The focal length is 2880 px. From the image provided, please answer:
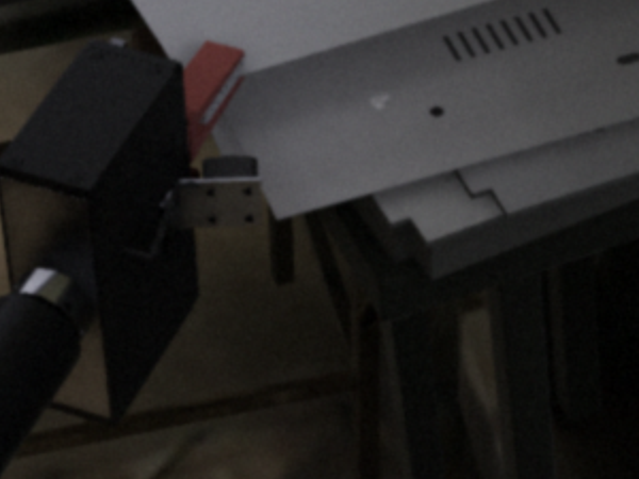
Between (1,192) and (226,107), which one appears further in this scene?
(226,107)

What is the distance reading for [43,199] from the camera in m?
1.17

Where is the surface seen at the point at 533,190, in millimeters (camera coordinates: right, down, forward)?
(99, -23, 1325)

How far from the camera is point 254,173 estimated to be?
1246 mm

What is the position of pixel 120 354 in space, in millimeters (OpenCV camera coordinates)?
(-85, 49, 1231)

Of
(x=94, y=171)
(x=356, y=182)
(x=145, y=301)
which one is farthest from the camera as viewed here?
(x=356, y=182)

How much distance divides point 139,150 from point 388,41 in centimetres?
23.7

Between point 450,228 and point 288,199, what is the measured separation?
7.6 centimetres

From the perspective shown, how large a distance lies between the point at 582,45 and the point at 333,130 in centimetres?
13.3

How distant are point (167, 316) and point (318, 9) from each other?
0.17m

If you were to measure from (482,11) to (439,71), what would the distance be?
4.8 centimetres

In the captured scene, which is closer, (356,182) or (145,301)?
(145,301)

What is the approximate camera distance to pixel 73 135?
1178 mm

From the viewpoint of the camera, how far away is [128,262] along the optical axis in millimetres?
1213

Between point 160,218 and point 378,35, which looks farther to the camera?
point 378,35

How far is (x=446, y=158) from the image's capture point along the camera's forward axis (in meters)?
1.34

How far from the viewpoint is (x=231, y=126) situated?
4.447ft

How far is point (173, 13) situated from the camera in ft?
4.41

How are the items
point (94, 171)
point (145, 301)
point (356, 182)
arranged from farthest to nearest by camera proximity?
point (356, 182) → point (145, 301) → point (94, 171)

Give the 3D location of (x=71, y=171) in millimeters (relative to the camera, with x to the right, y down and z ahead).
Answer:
(-100, -27, 1162)

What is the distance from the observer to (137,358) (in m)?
1.25

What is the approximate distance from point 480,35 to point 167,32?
6.32 inches

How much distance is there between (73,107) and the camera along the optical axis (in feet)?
3.91
